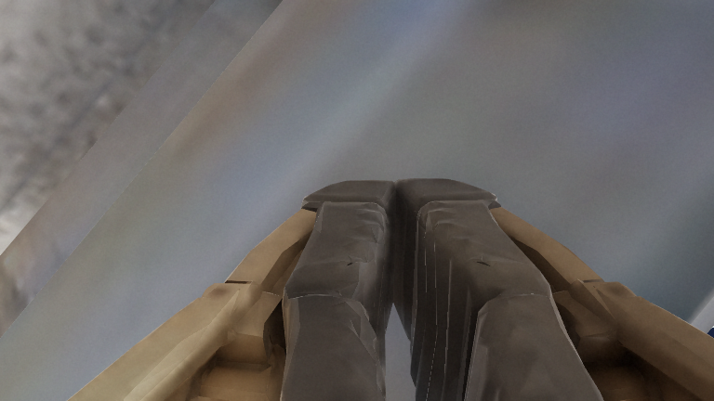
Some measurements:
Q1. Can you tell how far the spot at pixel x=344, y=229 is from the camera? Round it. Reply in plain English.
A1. The camera depth at the spot at pixel x=344, y=229 is 0.08 m.

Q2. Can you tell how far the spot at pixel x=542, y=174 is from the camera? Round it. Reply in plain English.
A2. The camera depth at the spot at pixel x=542, y=174 is 0.11 m.

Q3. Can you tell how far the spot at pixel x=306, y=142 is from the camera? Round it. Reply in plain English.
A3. The camera depth at the spot at pixel x=306, y=142 is 0.15 m.

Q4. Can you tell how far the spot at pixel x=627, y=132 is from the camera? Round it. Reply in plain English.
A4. The camera depth at the spot at pixel x=627, y=132 is 0.11 m.

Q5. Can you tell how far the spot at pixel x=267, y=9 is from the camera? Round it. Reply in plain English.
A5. The camera depth at the spot at pixel x=267, y=9 is 0.38 m.

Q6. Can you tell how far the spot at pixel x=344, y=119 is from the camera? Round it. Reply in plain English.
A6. The camera depth at the spot at pixel x=344, y=119 is 0.15 m.

